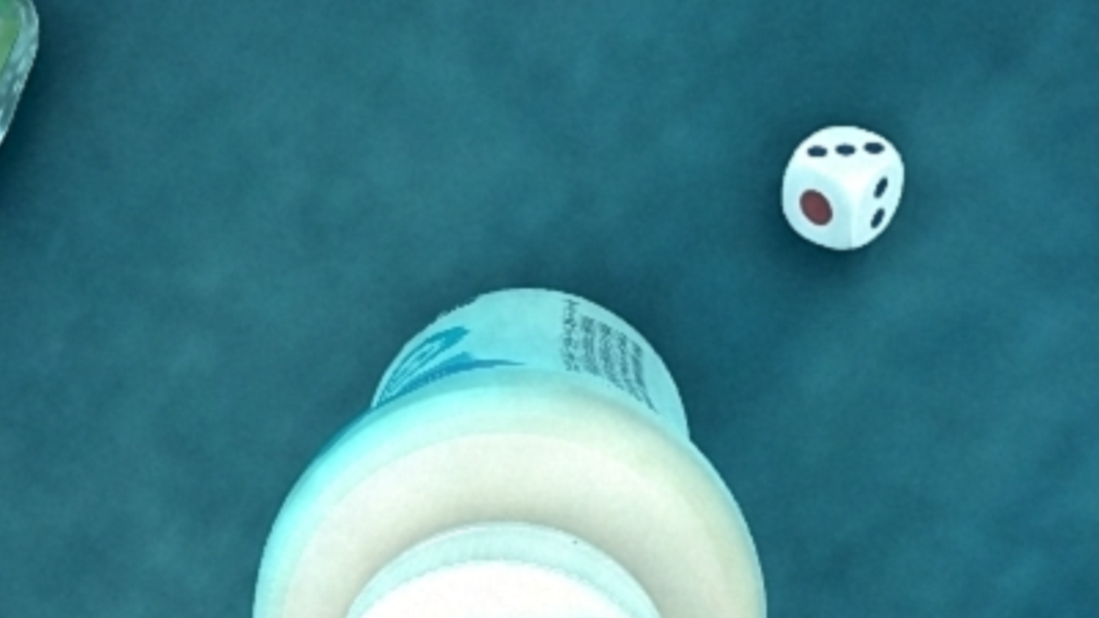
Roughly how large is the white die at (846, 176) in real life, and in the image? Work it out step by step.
True size ≈ 2.3 cm
Endpoints: (814, 241), (869, 132)
Apparent size = sqrt((869 - 814)^2 + (241 - 132)^2) = 122 px
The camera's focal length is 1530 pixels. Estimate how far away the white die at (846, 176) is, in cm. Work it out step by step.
Depth = focal length * true size / apparent size = 1530 * 2.3 / 122 = 28.8 cm
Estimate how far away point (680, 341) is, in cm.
32.0
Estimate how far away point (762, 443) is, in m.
0.32
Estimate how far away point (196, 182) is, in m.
0.32
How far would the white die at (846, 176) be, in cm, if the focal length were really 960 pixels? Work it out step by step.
Depth = focal length * true size / apparent size = 960 * 2.3 / 122 = 18.1 cm
